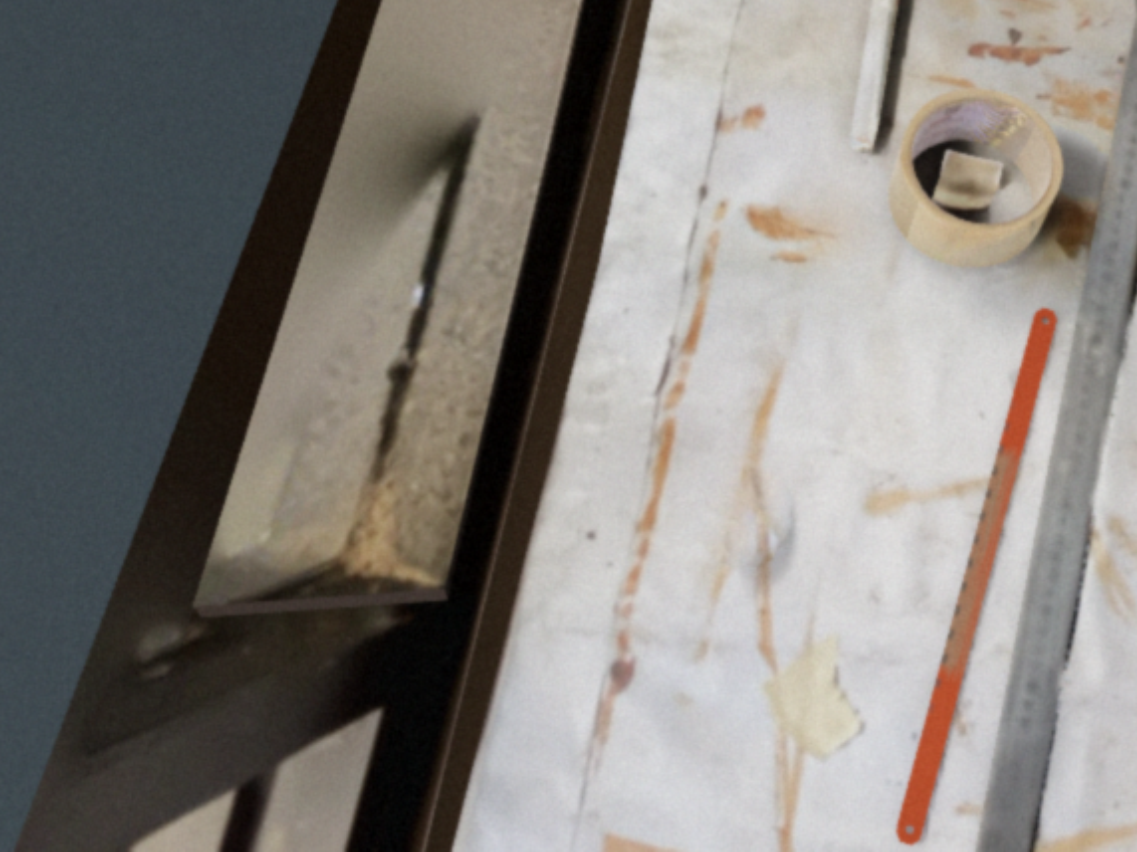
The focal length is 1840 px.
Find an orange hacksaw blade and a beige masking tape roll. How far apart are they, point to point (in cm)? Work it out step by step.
Orange hacksaw blade: at (982, 554), depth ≈ 94.9 cm
Beige masking tape roll: at (1042, 164), depth ≈ 100.7 cm
Difference in the image plane ≈ 20.9 cm
Depth difference = 100.7 − 94.9 = 5.8 cm
Distance = √(difference in the image plane² + depth difference²) = √(20.9² + 5.8²) = 21.7 cm
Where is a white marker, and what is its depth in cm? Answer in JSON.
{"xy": [863, 140], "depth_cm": 102.9}
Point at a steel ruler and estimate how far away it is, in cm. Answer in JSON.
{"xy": [1064, 506], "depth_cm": 96.1}
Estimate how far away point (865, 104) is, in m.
1.037
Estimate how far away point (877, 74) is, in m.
1.045
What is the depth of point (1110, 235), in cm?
102.3
